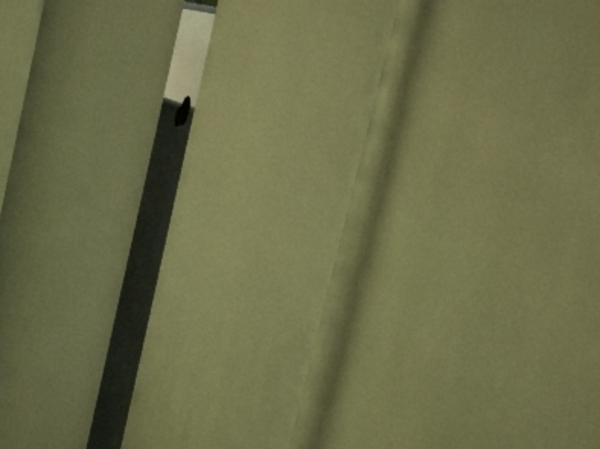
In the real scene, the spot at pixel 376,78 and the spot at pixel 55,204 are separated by 7 cm, point to point.
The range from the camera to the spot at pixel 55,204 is 59 cm.
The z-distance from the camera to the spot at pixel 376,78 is 56 cm.
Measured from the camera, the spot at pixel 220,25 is 59 cm away.
